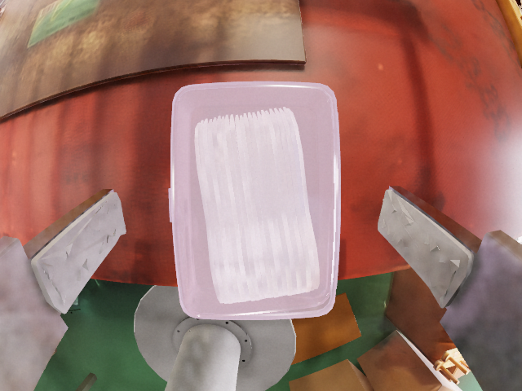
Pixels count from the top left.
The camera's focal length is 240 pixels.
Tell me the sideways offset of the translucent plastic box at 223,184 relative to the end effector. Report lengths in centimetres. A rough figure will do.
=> 1 centimetre to the left
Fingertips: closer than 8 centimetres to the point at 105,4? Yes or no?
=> No
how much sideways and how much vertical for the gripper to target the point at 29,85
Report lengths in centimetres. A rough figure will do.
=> 15 centimetres to the left; 6 centimetres up
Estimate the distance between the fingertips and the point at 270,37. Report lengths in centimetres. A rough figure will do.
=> Around 9 centimetres
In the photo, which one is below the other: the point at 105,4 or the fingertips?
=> The fingertips
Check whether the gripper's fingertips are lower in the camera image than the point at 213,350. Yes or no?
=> No
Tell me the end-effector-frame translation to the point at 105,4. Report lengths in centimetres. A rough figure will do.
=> 9 centimetres to the left; 11 centimetres up; 7 centimetres forward
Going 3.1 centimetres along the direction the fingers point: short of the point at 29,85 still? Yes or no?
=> Yes
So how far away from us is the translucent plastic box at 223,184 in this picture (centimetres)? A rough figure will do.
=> Around 8 centimetres
